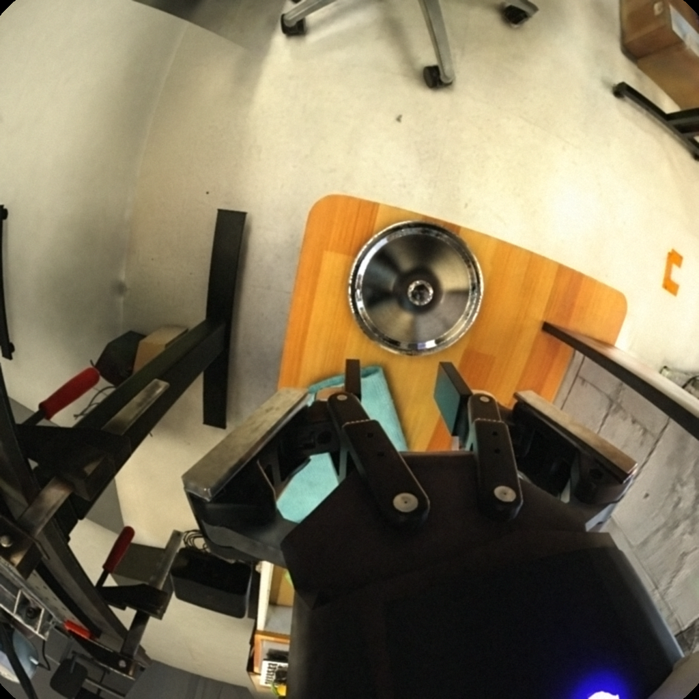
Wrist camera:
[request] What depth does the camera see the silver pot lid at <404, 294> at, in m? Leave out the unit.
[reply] 0.230
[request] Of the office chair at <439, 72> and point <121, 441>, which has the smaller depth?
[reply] point <121, 441>
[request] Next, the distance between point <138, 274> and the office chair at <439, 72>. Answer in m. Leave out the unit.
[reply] 0.929
